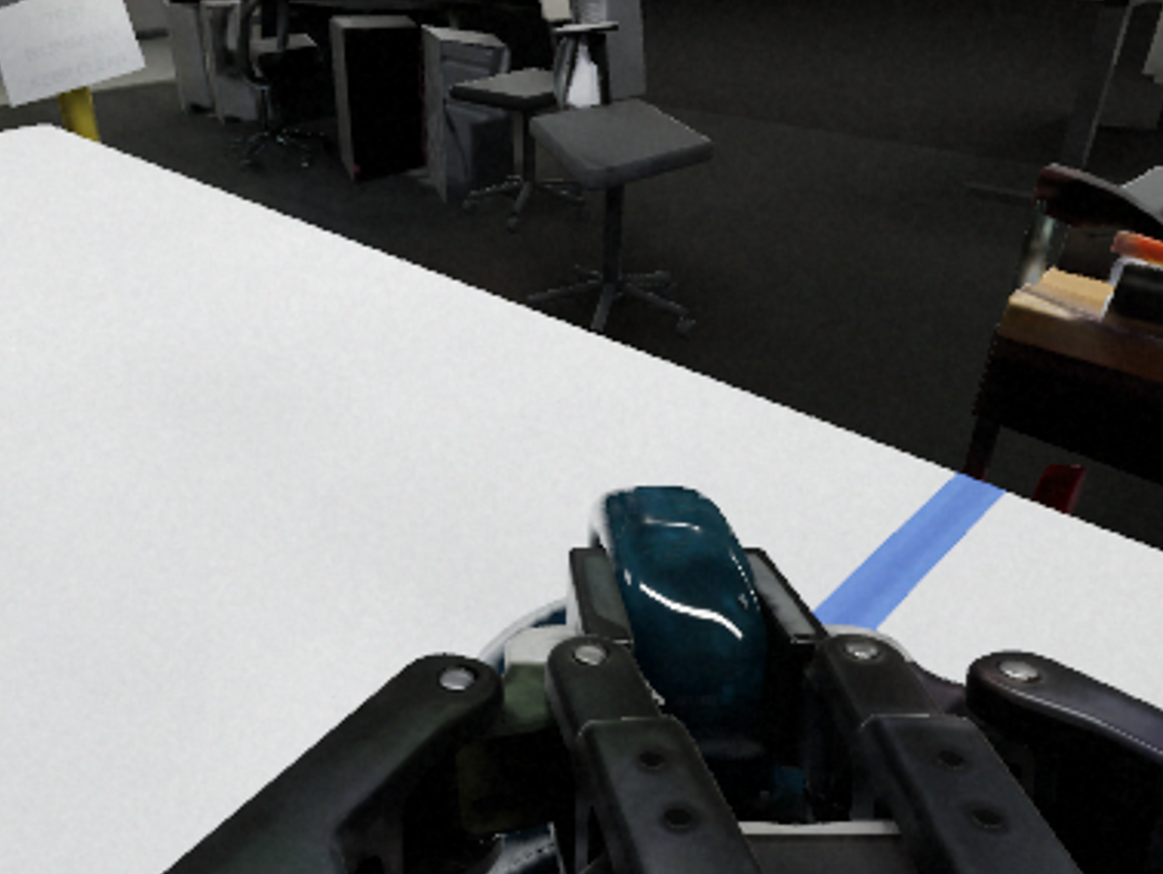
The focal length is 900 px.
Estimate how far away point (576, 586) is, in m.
0.151
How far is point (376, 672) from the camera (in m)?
0.353
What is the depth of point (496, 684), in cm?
11.7
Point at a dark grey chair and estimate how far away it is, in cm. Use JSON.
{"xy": [601, 149], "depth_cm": 202.5}
